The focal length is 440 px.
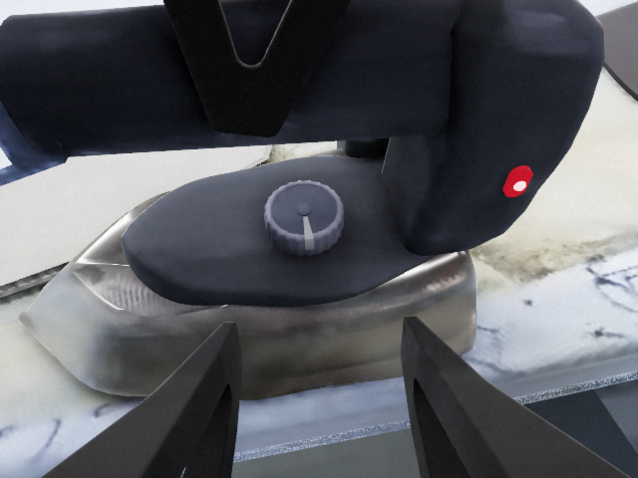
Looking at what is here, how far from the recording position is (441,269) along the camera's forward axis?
149mm

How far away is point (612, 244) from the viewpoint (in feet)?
0.693

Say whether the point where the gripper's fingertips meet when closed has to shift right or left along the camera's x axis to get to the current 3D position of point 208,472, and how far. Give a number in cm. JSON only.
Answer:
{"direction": "left", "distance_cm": 2.3}

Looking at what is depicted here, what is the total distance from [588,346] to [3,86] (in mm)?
212

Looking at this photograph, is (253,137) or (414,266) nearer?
(253,137)

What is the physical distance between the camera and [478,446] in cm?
6.2

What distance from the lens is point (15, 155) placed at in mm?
105

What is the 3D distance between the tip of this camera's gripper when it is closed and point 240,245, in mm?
53

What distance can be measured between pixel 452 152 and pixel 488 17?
33 mm

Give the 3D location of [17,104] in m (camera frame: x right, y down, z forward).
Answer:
(-0.064, -0.029, 0.094)

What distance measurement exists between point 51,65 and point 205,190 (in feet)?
0.255

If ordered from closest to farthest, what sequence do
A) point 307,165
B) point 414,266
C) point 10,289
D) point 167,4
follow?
point 167,4, point 414,266, point 307,165, point 10,289

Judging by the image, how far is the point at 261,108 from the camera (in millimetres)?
95

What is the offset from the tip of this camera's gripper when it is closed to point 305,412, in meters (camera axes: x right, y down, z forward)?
(-0.006, 0.042, 0.059)

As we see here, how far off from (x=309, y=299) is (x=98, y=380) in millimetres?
87

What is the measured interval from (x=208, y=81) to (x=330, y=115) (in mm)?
30

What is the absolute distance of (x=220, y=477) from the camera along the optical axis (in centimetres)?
9.1

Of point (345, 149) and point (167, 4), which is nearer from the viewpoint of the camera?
point (167, 4)

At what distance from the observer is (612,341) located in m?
0.183

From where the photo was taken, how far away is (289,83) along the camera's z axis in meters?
0.093

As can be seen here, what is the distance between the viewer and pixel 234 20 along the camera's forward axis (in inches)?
3.81

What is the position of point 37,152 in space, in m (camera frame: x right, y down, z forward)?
(-0.066, -0.020, 0.104)

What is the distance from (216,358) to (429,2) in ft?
0.298

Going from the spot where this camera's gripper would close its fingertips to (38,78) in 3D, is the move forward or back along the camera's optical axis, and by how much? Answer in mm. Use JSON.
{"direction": "back", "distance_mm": 20}

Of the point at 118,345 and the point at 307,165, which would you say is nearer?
the point at 118,345

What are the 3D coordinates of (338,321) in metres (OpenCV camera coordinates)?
(0.006, 0.027, 0.144)

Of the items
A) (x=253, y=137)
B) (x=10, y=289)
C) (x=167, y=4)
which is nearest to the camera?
(x=167, y=4)
